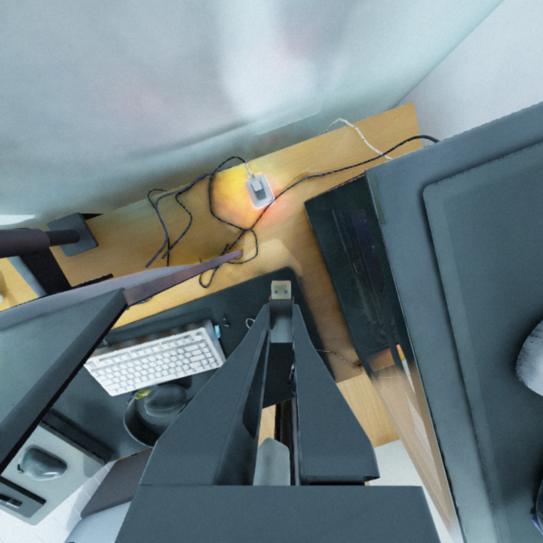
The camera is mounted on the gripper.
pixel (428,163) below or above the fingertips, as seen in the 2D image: above
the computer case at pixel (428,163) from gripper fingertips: 12.4 centimetres
